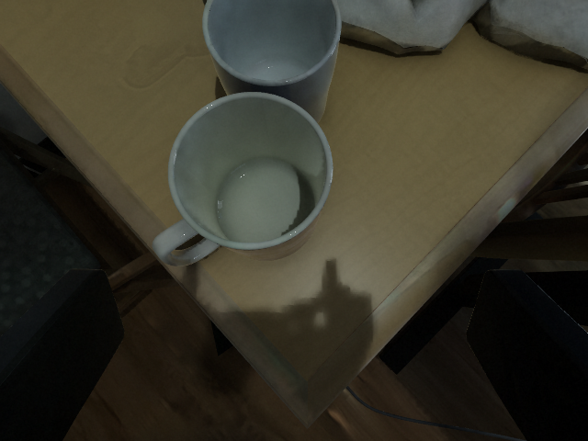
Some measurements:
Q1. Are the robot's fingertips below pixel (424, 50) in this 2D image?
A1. Yes.

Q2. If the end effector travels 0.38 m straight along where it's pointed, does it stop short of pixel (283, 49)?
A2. No.

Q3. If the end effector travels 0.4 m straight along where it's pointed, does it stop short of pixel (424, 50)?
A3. No.

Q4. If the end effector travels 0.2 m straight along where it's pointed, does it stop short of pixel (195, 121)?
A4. No.

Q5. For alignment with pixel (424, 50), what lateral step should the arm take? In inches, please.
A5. Right by 4.2 in.

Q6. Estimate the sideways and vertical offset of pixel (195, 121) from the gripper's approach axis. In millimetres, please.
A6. Left by 48 mm / up by 25 mm.

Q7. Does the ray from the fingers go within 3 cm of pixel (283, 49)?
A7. No.

